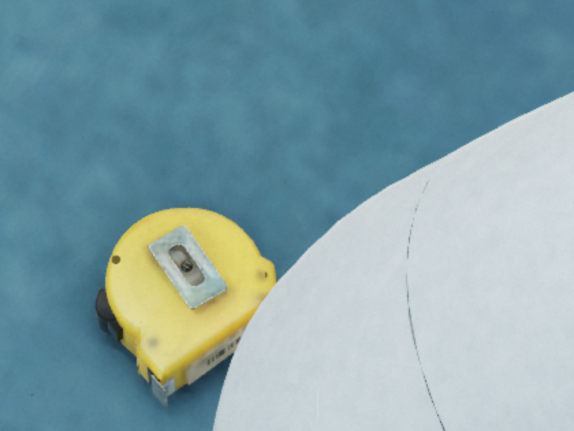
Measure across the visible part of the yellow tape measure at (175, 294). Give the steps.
True span ≈ 6.4 cm
Opposite edges: (121, 340), (247, 235)
Span in the image = sqrt((247 - 121)^2 + (340 - 235)^2) = 164 px
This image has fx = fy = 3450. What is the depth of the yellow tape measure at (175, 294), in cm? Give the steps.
Depth = focal length * true span / span in the image = 3450 * 6.4 / 164 = 134.6 cm
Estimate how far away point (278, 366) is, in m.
0.740
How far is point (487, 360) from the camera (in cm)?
69.1
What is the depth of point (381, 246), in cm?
72.5
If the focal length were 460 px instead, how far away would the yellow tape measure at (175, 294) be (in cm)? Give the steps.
Depth = focal length * true span / span in the image = 460 * 6.4 / 164 = 18.0 cm
